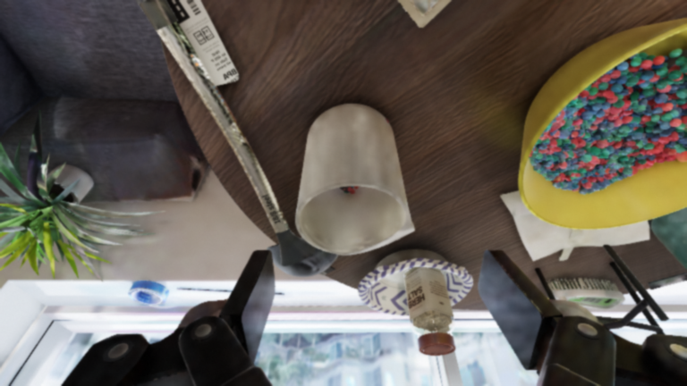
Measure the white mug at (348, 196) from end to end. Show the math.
Real size ≈ 11.8 cm
Endpoints: (329, 109), (360, 252)
Apparent size = √((360 - 329)² + (252 - 109)²) = 146 px
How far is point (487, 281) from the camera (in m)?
0.120
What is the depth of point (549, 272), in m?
0.449
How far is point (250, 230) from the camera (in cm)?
97.1
